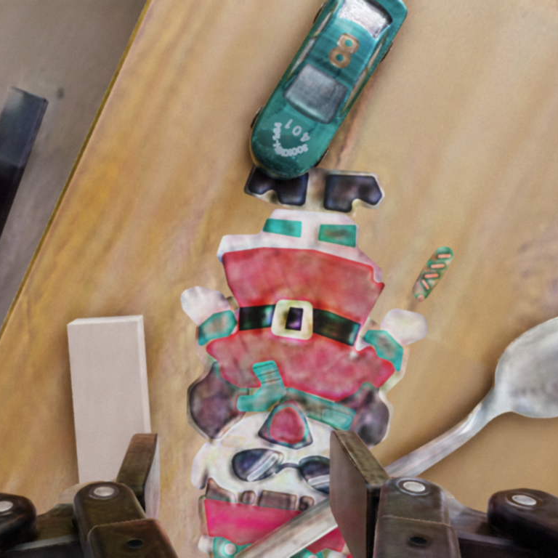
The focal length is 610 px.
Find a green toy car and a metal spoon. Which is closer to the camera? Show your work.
Green toy car: at (348, 40), depth ≈ 19.6 cm
Metal spoon: at (535, 373), depth ≈ 22.0 cm
Comparison: 19.6 < 22.0
Answer: green toy car
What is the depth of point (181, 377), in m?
0.22
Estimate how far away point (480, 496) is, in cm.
22.5
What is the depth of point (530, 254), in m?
0.22
